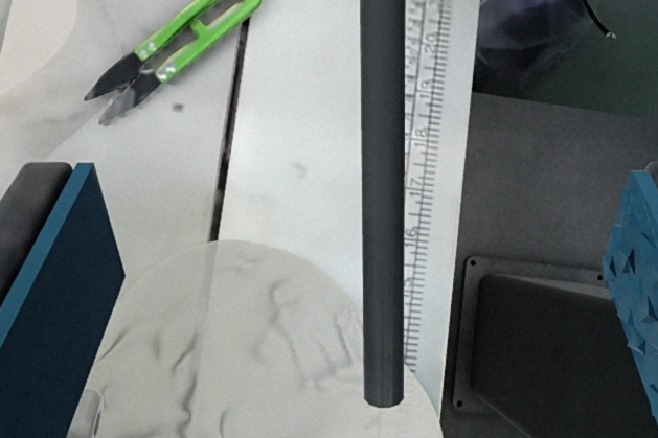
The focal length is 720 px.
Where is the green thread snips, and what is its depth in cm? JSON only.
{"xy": [224, 24], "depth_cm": 35.7}
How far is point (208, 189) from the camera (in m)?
0.352
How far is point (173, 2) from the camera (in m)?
0.361
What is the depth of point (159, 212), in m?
0.347
